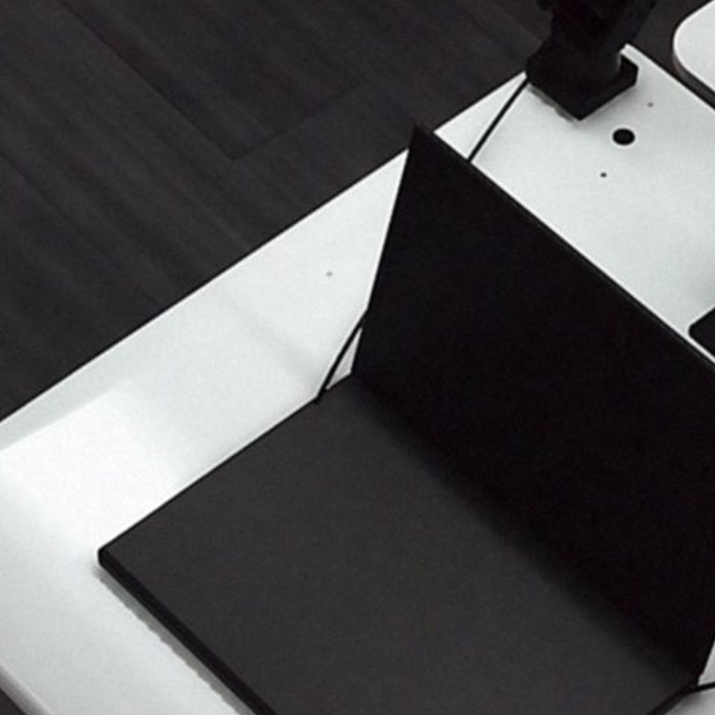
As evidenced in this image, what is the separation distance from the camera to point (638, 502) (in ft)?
8.546

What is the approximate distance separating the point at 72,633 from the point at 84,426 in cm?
19.2

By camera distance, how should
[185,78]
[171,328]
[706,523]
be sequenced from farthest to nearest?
[185,78] → [171,328] → [706,523]

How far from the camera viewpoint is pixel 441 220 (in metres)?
2.653

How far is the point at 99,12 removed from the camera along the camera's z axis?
4108 mm

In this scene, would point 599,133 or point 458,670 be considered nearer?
point 458,670

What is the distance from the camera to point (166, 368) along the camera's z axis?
2.824 m

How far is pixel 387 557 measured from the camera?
2.690 m

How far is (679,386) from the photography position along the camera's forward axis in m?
2.528

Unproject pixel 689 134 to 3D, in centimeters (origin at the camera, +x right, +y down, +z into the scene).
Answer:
(27.4, -18.4, 298.4)

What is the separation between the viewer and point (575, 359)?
259.9 centimetres

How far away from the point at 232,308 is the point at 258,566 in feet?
0.869

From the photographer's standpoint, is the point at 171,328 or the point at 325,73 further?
the point at 325,73

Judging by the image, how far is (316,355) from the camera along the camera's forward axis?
2.834 m

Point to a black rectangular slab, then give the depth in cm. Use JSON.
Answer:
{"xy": [378, 555], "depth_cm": 269.1}

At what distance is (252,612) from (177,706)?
0.090 meters

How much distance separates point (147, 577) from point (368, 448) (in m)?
0.203

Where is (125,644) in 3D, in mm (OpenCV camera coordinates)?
(-171, 211, 2662)
